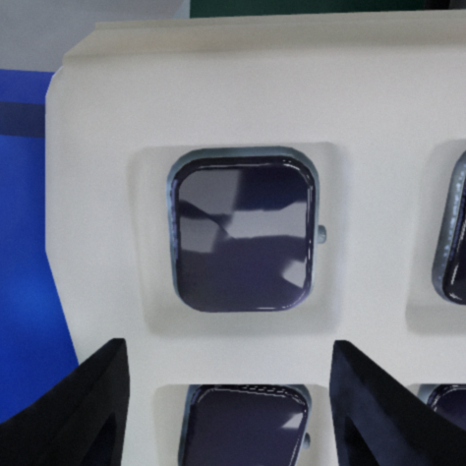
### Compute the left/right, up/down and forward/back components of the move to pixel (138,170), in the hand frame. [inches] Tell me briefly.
Shift 1.0 in left, 1.0 in up and 1.7 in forward.

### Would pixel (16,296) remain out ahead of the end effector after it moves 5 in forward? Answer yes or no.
No.

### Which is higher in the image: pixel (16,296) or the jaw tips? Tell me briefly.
Pixel (16,296) is higher in the image.

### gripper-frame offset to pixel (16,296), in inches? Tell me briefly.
Go 3.2 in left, 1.6 in down and 3.2 in forward.

